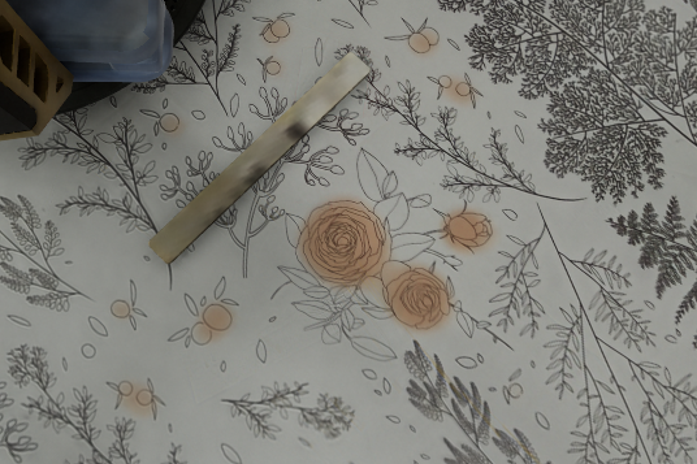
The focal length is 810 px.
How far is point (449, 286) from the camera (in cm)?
35.8
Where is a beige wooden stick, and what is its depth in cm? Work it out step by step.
Location: (284, 137)
Endpoints: (157, 254), (362, 61)
Size in the image = √((362 − 157)² + (254 − 61)²) = 282 px
True size ≈ 13.0 cm
Depth = focal length × true size ÷ size in the image = 810 × 13.0 ÷ 282 = 37.3 cm
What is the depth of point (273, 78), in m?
0.379
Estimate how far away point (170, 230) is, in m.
0.359
